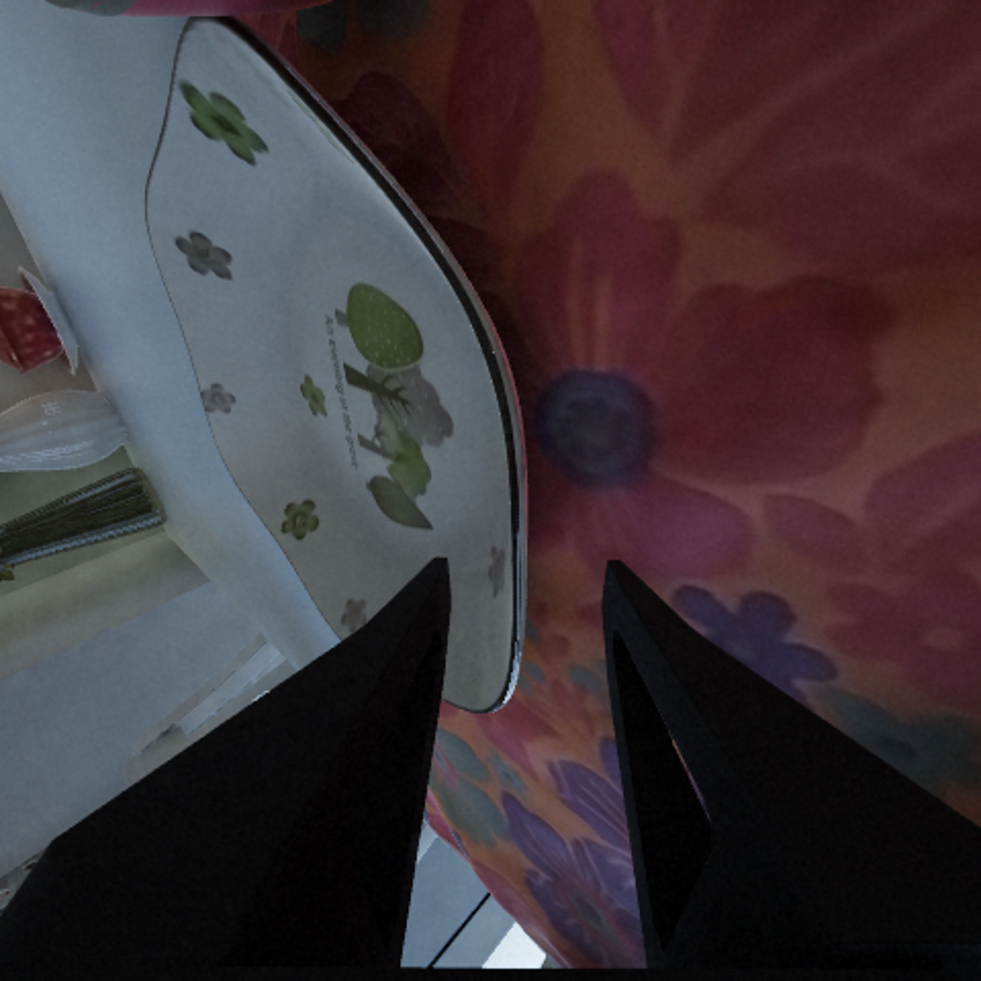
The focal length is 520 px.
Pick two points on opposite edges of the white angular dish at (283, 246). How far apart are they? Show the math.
Actual size ~ 18.1 cm
Opposite edges: (180, 36), (510, 697)
Apparent size = sqrt((510 - 180)**2 + (697 - 36)**2) = 739 px
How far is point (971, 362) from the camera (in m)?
0.07
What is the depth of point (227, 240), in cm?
18.2
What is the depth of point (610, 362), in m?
0.12
